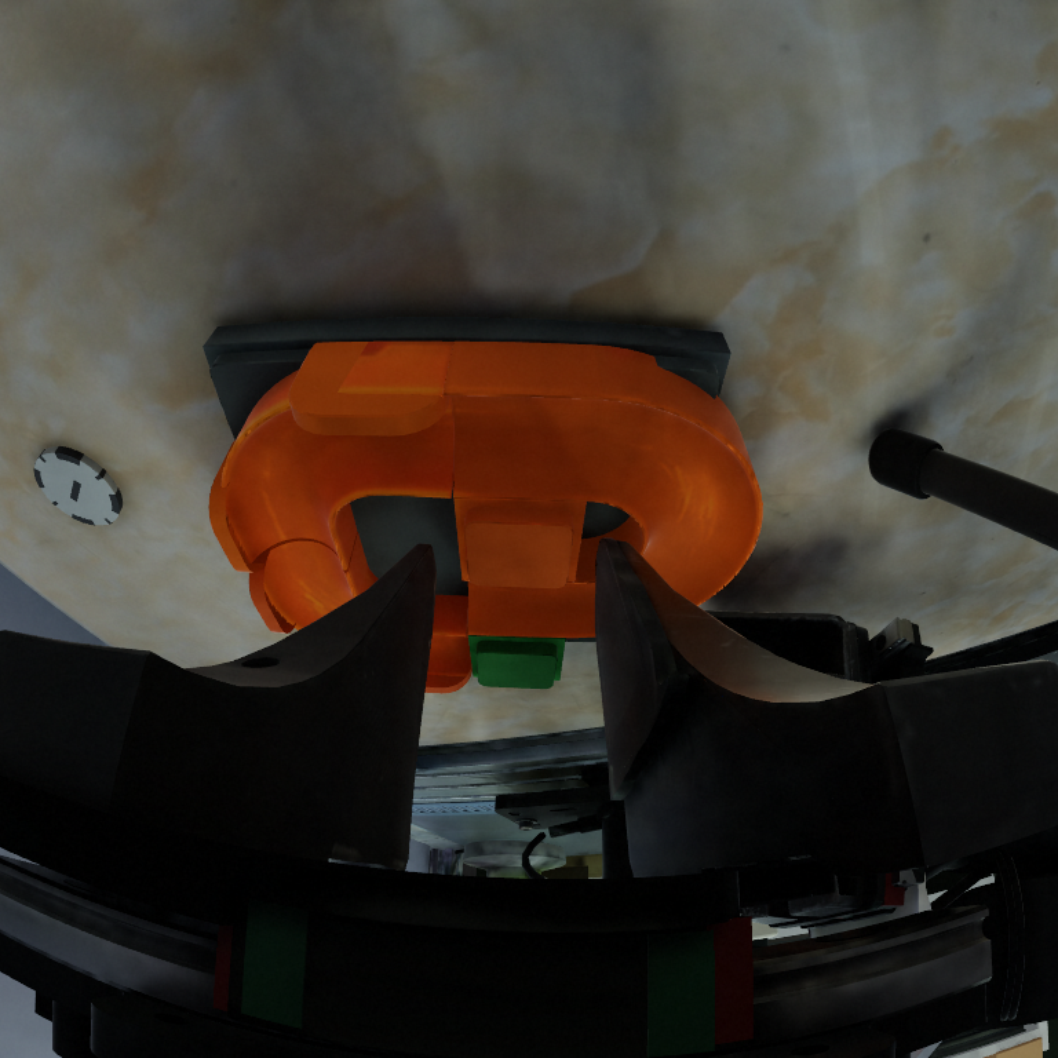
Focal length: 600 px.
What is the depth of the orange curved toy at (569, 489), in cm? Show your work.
Actual size ≈ 7.4 cm
Endpoints: (453, 489), (760, 489)
Apparent size = 760 − 453 = 307 px
Distance = focal length × actual size / apparent size = 600 × 7.4 / 307 = 14.5 cm
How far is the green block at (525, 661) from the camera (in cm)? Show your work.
Actual size ≈ 3.1 cm
Endpoints: (471, 660), (561, 663)
Apparent size = √((561 − 471)² + (663 − 660)²) = 90 px
Distance = focal length × actual size / apparent size = 600 × 3.1 / 90 = 20.7 cm
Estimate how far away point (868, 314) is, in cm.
12.9
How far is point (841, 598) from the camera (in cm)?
22.5
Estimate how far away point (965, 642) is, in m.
0.259
